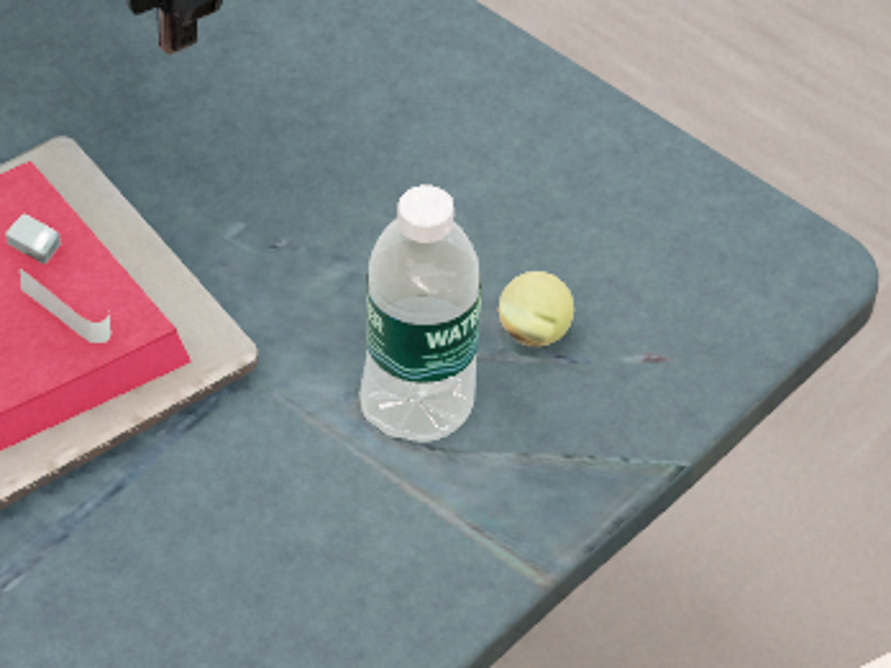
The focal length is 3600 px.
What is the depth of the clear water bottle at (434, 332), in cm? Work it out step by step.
Physical span ~ 6.3 cm
Edge pixels: (366, 328), (478, 335)
Span in the image = sqrt((478 - 366)**2 + (335 - 328)**2) = 112 px
Depth = focal length * physical span / span in the image = 3600 * 6.3 / 112 = 202.5 cm
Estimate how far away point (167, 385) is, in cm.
210.2
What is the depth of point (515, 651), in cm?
291.1
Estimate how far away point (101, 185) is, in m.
2.20
